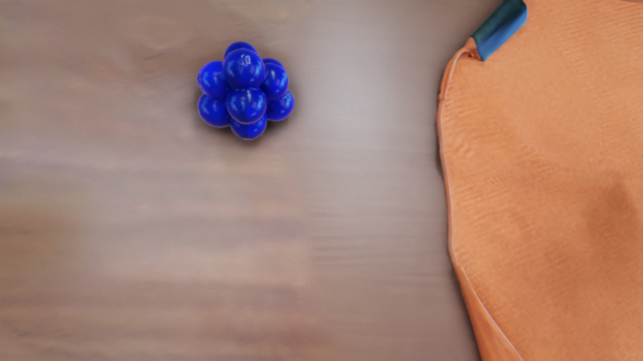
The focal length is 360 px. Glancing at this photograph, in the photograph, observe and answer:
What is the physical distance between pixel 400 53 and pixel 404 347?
0.513 feet

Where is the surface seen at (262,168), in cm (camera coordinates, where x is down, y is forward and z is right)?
(-0.6, 17.6, -2.9)

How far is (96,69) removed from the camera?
0.175 metres

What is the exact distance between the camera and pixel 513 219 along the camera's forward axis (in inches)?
7.45

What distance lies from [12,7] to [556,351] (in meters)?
0.317

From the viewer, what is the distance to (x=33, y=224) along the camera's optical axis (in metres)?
0.154

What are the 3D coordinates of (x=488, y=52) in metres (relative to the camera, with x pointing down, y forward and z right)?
(-0.075, 0.209, 0.098)

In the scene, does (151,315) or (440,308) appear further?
(440,308)

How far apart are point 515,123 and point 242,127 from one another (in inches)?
5.99

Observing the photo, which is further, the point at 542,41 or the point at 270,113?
the point at 542,41

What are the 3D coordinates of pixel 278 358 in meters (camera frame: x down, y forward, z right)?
(0.078, 0.156, -0.019)

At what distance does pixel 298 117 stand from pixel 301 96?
0.041 feet

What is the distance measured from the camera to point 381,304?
169mm

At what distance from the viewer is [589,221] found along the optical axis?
0.645 ft

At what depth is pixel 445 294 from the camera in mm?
175

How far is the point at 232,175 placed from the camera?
0.568 ft

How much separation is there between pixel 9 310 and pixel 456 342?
0.194m

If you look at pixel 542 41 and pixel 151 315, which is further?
pixel 542 41

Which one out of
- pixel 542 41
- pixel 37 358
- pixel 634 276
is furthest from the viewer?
pixel 542 41

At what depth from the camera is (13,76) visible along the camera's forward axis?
0.168m

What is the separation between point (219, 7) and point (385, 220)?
0.145 meters

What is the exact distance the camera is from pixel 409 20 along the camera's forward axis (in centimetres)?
21.2

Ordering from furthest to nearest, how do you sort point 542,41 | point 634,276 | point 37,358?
1. point 542,41
2. point 634,276
3. point 37,358
